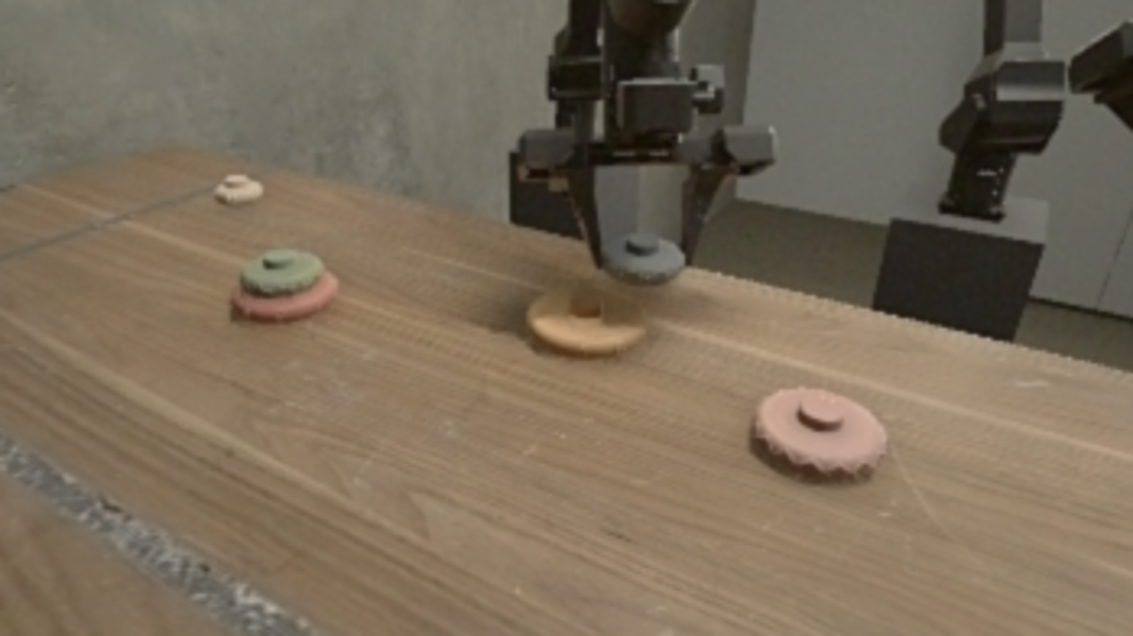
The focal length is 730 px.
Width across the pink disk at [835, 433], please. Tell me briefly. It measures about 8cm.
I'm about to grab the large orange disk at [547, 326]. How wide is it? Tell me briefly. Looks like 9cm.
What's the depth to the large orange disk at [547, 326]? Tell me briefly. It's about 55cm away.
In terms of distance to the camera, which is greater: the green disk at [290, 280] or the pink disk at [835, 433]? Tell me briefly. I think the green disk.
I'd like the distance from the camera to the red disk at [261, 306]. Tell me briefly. About 58cm from the camera.
